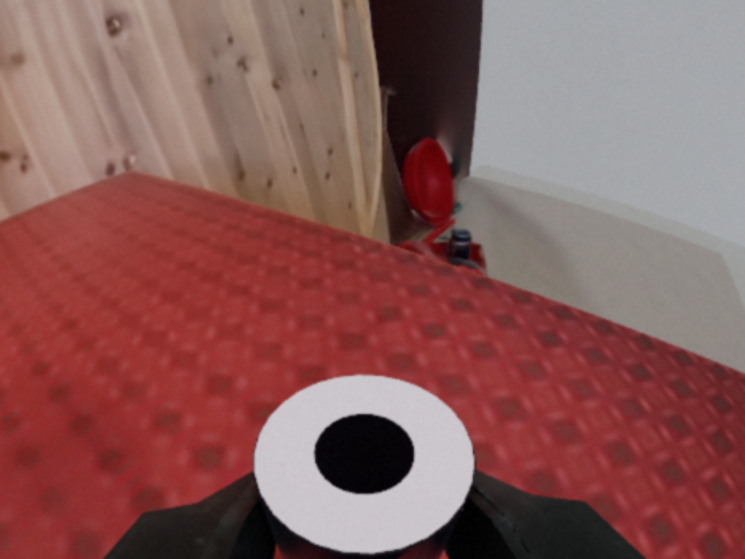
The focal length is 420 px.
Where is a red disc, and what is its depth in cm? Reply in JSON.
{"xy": [403, 168], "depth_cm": 189.0}
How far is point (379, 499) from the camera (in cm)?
4.5
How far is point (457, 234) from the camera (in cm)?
143.4
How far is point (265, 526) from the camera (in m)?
0.050
